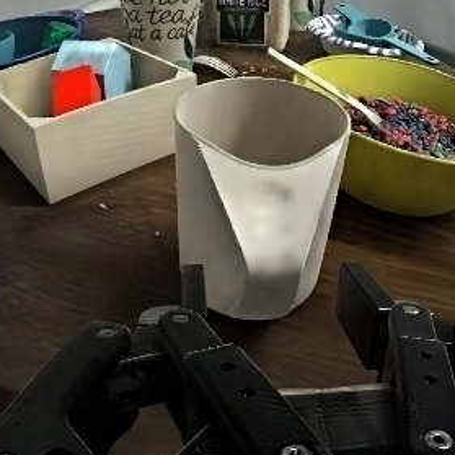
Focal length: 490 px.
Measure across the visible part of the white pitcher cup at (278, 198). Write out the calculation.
Real size ≈ 7.3 cm
Opposite edges: (177, 198), (335, 198)
Size in pixels = 335 - 177 = 158 px
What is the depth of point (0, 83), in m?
0.368
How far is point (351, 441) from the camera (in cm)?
8.2
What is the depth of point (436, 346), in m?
0.098
